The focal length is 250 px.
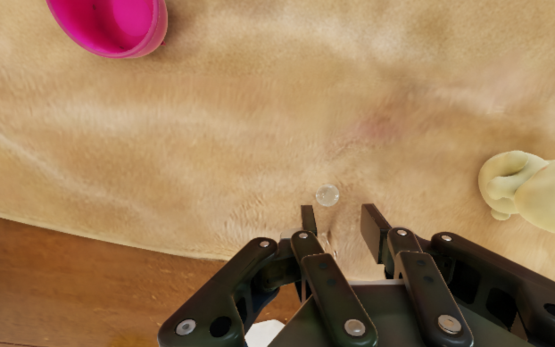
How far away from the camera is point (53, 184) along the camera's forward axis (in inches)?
8.70

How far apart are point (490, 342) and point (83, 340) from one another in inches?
14.07

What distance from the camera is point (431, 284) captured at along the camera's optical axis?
0.076 metres

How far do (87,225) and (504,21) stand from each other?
1.183 feet

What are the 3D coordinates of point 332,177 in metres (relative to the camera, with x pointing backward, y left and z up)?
(-0.207, -0.047, -0.004)

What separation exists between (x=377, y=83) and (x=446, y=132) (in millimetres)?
68

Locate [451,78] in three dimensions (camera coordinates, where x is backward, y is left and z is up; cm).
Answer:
(-18.4, -13.2, 7.1)

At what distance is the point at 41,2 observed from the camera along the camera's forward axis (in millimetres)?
189

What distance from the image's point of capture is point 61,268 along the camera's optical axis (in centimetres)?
25.1

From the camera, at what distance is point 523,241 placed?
20.1cm

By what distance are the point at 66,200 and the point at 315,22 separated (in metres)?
0.239

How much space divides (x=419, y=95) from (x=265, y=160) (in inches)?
5.05

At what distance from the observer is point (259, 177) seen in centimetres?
20.9

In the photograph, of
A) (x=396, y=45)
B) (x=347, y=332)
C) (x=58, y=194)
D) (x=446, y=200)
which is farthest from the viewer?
(x=58, y=194)

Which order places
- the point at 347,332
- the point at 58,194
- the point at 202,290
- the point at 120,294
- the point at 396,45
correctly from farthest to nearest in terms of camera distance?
the point at 120,294
the point at 58,194
the point at 396,45
the point at 202,290
the point at 347,332

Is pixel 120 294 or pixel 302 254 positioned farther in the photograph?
pixel 120 294

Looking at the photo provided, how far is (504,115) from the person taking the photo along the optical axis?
0.603ft

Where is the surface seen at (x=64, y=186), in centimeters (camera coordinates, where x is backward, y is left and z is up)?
(-22.1, 16.9, -1.2)

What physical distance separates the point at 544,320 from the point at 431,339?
3.9cm

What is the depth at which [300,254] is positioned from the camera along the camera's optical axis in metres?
0.104

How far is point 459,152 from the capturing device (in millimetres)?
194

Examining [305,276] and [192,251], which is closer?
[305,276]
